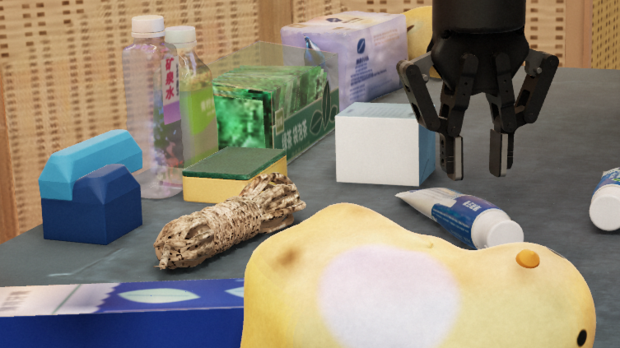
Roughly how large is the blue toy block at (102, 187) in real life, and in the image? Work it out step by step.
Real size ≈ 9.1 cm
Endpoints: (39, 187), (140, 187)
Size in pixels = 140 - 39 = 101 px
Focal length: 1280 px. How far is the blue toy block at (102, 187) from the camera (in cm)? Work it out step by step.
Distance from the camera = focal length · real size / size in pixels = 1280 · 9.1 / 101 = 115.3 cm
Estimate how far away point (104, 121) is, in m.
2.05
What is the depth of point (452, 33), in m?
1.02
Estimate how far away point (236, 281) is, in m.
0.86
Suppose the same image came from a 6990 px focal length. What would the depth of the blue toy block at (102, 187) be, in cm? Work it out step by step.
Distance from the camera = focal length · real size / size in pixels = 6990 · 9.1 / 101 = 629.8 cm
